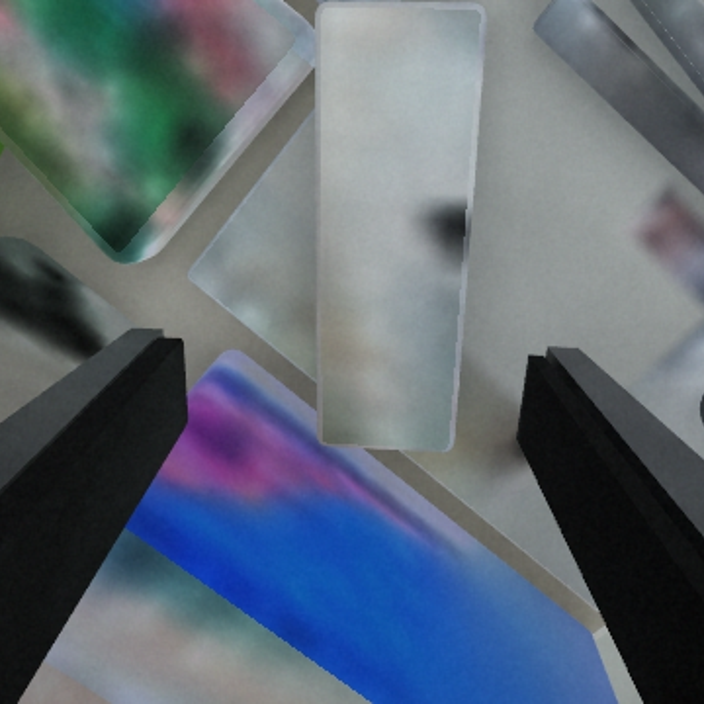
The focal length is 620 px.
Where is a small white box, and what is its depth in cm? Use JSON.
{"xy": [427, 94], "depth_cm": 13.2}
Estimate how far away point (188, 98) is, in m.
0.14
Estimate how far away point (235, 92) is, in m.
0.14
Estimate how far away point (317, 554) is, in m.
0.13
